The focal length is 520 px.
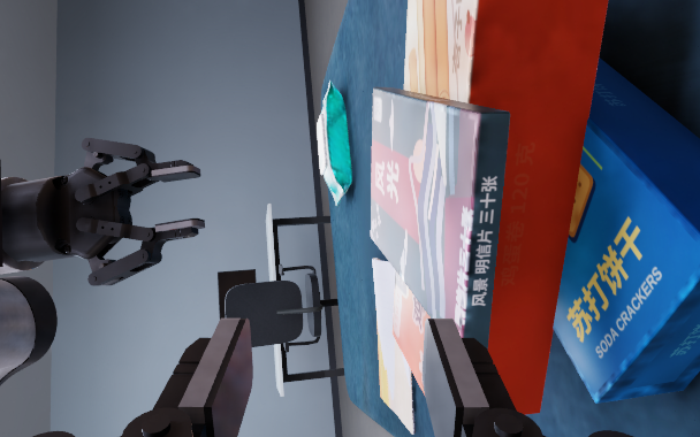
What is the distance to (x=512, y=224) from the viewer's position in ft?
0.774

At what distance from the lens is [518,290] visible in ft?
0.818

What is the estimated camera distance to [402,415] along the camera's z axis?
684mm

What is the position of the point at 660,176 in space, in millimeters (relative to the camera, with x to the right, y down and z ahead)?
(117, -16, 196)

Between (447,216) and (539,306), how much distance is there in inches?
3.25

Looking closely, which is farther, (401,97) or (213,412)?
(401,97)

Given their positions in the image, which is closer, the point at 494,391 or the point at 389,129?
the point at 494,391

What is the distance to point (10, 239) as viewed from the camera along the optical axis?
444 millimetres

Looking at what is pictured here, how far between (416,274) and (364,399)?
755mm

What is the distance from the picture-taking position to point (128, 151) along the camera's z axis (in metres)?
0.460

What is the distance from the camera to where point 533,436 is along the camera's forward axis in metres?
0.093

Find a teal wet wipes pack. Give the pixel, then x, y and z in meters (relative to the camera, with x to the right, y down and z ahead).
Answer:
(336, 174), at (-0.023, -0.079, 0.918)

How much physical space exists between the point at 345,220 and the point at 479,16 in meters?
0.825

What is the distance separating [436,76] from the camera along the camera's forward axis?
24.3 cm

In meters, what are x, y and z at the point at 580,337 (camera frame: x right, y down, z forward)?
(0.106, 0.055, 0.240)

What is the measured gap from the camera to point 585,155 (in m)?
0.228

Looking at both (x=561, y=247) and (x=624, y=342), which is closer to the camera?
(x=624, y=342)
